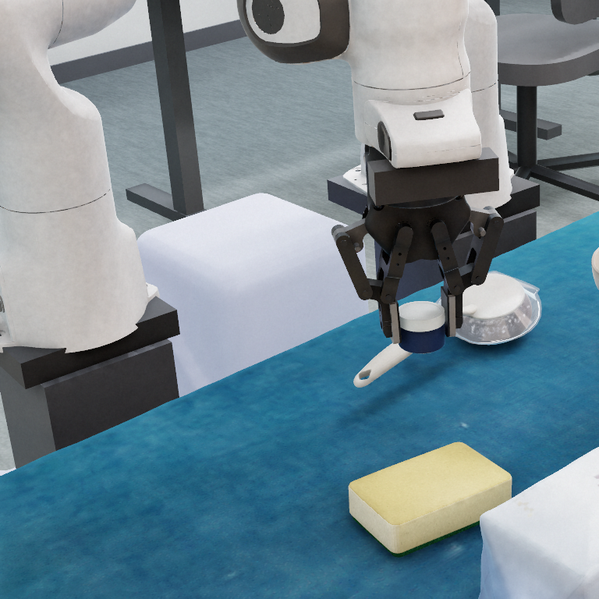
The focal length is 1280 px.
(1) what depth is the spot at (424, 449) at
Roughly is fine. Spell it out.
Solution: one hundred seven centimetres
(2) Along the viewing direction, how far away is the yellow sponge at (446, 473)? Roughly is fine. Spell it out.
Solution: ninety-eight centimetres
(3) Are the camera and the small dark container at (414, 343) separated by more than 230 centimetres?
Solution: no
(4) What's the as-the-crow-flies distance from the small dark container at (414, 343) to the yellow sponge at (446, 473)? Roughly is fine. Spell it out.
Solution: eleven centimetres
